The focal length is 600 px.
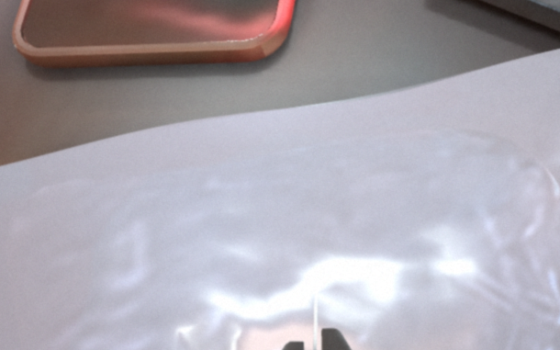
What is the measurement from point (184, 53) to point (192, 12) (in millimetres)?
13

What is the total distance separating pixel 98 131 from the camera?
0.174m

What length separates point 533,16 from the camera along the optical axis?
0.548 ft

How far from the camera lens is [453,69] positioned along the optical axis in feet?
0.570

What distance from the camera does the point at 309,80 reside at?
0.575 ft

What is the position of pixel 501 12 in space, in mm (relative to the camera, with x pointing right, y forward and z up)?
(67, 178, 49)

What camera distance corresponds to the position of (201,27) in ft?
0.564

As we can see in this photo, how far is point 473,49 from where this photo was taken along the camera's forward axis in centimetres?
17.5

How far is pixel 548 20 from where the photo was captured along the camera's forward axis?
165 millimetres

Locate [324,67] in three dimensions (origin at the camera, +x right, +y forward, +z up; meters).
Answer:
(0.013, 0.176, 0.031)

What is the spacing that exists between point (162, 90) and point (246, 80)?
0.97 inches

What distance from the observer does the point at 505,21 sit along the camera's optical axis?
177mm

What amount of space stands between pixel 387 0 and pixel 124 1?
3.06 inches

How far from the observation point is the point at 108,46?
6.73 inches

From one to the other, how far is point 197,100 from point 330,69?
0.130 ft

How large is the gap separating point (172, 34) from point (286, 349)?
0.336 ft

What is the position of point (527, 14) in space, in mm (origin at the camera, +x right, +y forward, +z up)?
(70, 167, 45)
